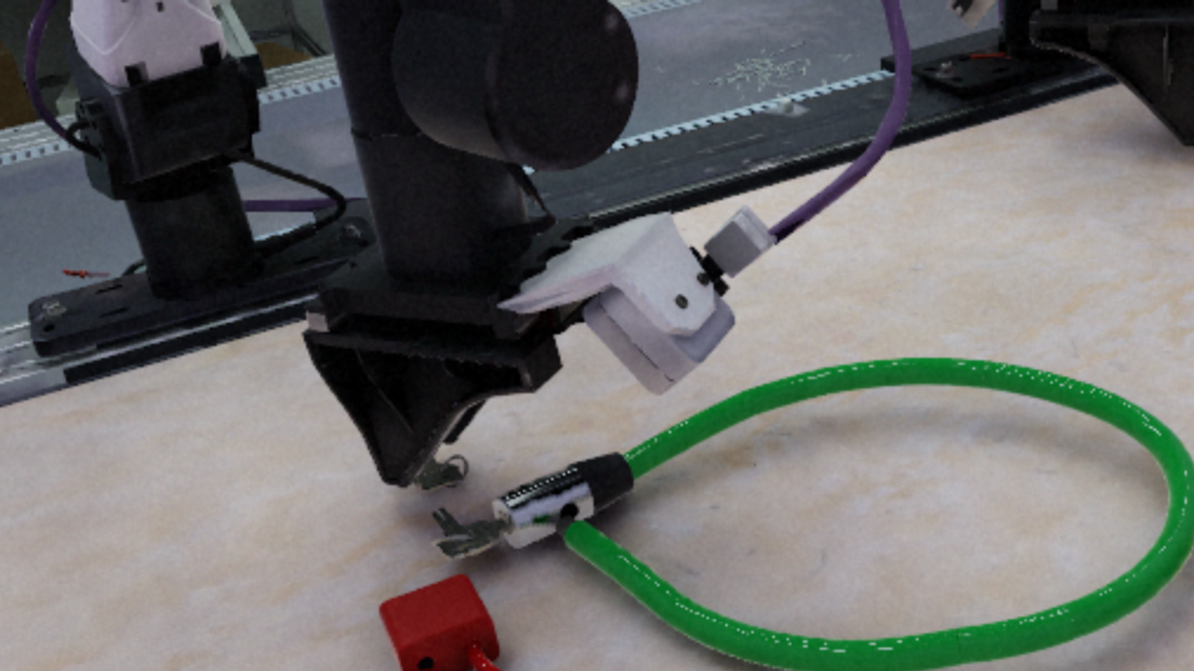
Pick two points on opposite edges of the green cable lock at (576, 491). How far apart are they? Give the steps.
Actual span ≈ 5.5 cm
Endpoints: (506, 522), (630, 468)
Apparent span = sqrt((630 - 506)^2 + (522 - 468)^2) = 135 px
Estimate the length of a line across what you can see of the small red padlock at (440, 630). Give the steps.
Actual span ≈ 3.5 cm
Endpoints: (391, 649), (489, 613)
Apparent span = sqrt((489 - 391)^2 + (649 - 613)^2) = 104 px
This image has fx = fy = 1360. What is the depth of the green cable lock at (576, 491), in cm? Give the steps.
Depth = focal length * actual span / apparent span = 1360 * 5.5 / 135 = 55.4 cm
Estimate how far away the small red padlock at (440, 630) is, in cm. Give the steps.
Depth = focal length * actual span / apparent span = 1360 * 3.5 / 104 = 45.8 cm
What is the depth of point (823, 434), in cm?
58.6
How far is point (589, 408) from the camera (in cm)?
63.1
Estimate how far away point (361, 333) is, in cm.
51.2
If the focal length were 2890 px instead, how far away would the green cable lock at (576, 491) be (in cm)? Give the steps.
Depth = focal length * actual span / apparent span = 2890 * 5.5 / 135 = 117.7 cm
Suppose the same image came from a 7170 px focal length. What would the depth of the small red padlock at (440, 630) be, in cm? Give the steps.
Depth = focal length * actual span / apparent span = 7170 * 3.5 / 104 = 241.3 cm
